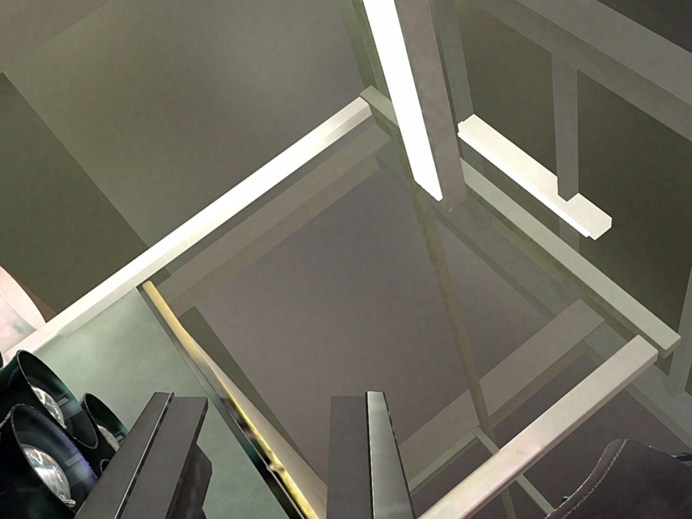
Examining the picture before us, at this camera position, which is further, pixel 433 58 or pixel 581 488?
pixel 433 58

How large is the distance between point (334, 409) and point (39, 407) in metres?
0.672

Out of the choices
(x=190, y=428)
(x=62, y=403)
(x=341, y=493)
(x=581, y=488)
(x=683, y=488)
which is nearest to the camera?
(x=341, y=493)

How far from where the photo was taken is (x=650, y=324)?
0.928 metres

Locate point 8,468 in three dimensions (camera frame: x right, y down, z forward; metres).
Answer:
(-0.270, 0.168, 0.631)

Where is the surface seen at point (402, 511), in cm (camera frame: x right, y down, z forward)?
(0.9, 4.2, 13.2)

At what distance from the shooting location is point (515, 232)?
1.066 meters

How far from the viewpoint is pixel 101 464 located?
800mm

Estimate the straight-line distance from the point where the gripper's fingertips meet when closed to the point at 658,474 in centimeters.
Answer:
14.3

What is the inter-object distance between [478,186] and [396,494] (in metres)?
0.987

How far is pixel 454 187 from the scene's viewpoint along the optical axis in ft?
3.589

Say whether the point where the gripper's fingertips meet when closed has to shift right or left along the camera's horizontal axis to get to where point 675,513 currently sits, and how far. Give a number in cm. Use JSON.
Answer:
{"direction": "right", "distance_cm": 11.7}

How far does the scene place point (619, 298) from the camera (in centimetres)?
95.6

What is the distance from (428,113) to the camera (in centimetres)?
96.1

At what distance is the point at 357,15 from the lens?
1118mm

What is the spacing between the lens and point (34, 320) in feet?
4.276

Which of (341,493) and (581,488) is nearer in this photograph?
(341,493)

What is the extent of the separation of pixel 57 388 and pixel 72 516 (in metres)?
0.270

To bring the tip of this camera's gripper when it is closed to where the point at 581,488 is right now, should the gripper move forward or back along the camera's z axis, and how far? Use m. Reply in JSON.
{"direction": "forward", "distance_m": 0.108}

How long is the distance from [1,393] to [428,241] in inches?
37.86

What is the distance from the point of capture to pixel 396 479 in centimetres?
14.1

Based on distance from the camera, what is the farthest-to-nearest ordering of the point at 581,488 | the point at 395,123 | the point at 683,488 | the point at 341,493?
1. the point at 395,123
2. the point at 581,488
3. the point at 683,488
4. the point at 341,493

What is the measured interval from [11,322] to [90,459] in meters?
0.391

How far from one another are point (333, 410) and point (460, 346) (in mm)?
1816

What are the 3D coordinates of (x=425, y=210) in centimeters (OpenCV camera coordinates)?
(14.9, -9.2, 148.7)

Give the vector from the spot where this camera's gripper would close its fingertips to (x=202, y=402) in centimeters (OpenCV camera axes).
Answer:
(-1.4, -0.8, -0.5)
